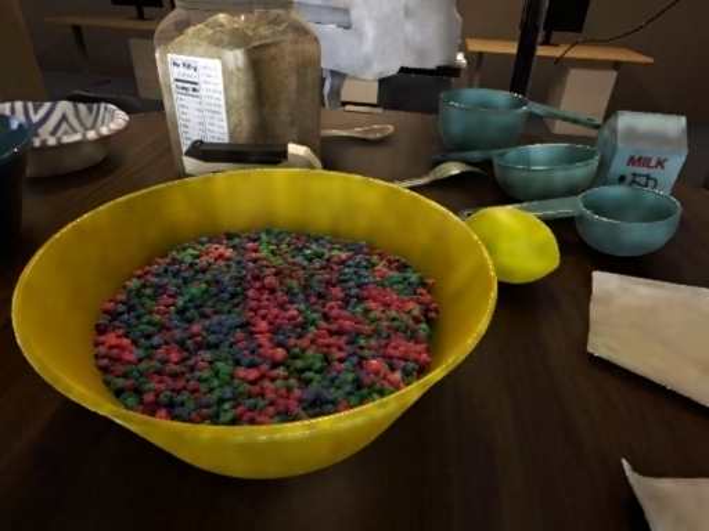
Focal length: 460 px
From this vantage point, how far off is the small red ball seen at 338,351 (inches)?
approximately 7.1 in

How far off is the large teal measuring cup seen at 488,115 from whoever took this picture (inches)?
approximately 17.1 in

Work out how far the yellow bowl seen at 366,206 is from the camera's viewpoint. (Unit: inches)
approximately 9.8 in

Where along the depth axis is the spoon seen at 371,132, counting from the camera (inches)?
approximately 20.9 in

Camera distance of point 133,286 (inches)?
approximately 8.1 in

Along the camera's viewing axis, how much farther is point 274,161 than point 382,250 (inches)?
approximately 1.8 in

How far is the yellow bowl seen at 366,206 to the large teal measuring cup seen at 488,115 (inches)?
approximately 9.8 in

Tell me the distance from the viewpoint to point 596,199. (Unit: inches)
approximately 13.4 in

